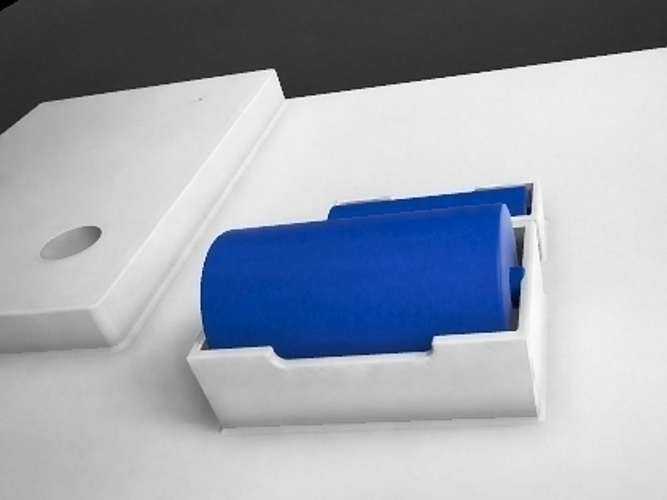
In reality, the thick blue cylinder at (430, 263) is 0.03 m wide.
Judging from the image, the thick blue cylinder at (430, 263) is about 0.06 m long.
